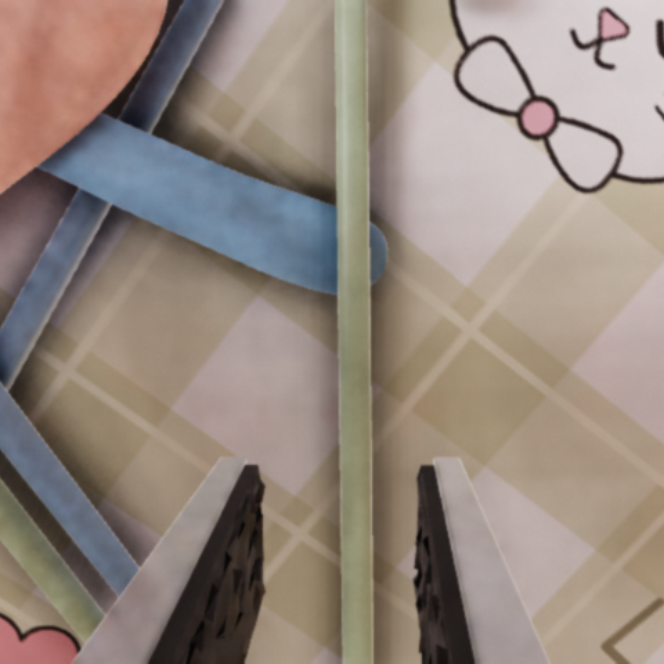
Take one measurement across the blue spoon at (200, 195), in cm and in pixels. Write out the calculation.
Real size ≈ 1.6 cm
Edge pixels: (184, 236), (214, 161)
Apparent size = sqrt((214 - 184)^2 + (236 - 161)^2) = 81 px
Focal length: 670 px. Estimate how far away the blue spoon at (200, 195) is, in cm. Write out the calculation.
Distance = focal length * real size / apparent size = 670 * 1.6 / 81 = 13.2 cm
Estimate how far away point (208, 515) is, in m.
0.083
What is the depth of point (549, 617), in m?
0.164
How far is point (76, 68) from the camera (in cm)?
11.2
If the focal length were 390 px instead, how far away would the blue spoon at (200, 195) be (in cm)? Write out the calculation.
Distance = focal length * real size / apparent size = 390 * 1.6 / 81 = 7.7 cm
